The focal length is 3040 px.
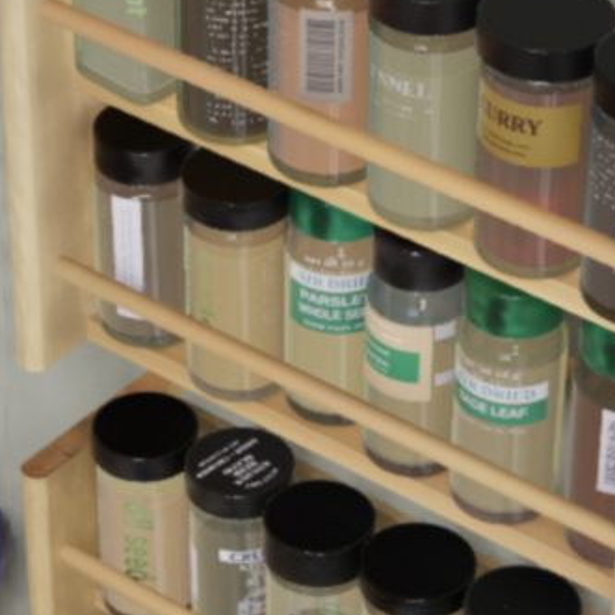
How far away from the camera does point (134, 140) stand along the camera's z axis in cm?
126.1

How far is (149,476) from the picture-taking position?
52.92 inches

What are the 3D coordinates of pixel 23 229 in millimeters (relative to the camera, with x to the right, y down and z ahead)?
(-119, -33, 1275)

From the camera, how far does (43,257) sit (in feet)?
4.23

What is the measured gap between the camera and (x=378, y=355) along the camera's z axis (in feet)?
3.99

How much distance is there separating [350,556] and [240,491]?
60mm

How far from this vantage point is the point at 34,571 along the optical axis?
1.39 meters

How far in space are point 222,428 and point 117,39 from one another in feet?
0.86

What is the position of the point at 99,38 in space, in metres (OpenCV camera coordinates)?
(-0.082, -0.107, 1.204)

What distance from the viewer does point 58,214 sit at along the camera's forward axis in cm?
128.5

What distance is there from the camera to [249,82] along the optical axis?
1.17 m

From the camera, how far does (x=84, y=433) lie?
4.526ft

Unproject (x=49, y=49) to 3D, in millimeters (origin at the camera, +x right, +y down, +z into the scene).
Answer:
(-105, -105, 1234)

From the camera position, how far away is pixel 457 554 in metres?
1.29

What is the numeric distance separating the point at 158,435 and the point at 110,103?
0.17 meters
